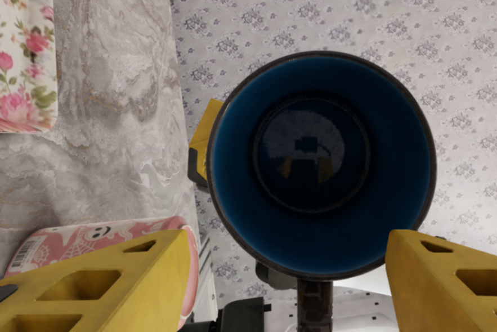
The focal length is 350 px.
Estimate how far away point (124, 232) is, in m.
0.264
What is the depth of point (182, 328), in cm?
49.5
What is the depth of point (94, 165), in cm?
37.4
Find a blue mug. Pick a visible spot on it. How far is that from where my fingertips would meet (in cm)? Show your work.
Where the fingertips would meet: at (286, 245), depth ~ 9.2 cm
Blue mug: at (307, 173), depth ~ 21.1 cm
Forward = object depth - fingertip depth = 21.1 - 9.2 = 11.9 cm
Right of the fingertips ~ 1.2 cm
Down from the fingertips ~ 0.1 cm
Total distance = sqrt(forward**2 + right**2 + down**2) = sqrt(11.9**2 + 1.2**2 + 0.1**2) = 12.0 cm
